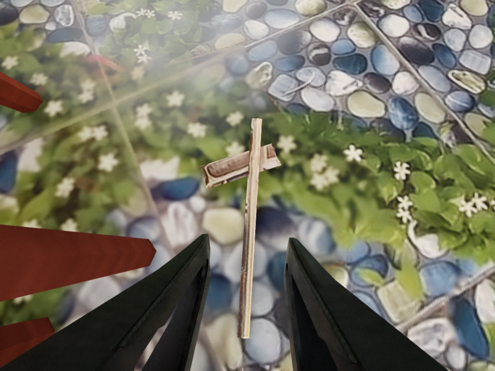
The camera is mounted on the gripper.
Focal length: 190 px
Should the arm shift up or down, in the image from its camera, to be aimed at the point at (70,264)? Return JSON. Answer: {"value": "down"}
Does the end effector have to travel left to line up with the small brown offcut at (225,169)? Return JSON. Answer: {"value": true}
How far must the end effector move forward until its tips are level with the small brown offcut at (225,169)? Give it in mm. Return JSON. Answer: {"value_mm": 139}
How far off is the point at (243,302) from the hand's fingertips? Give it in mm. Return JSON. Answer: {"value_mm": 132}
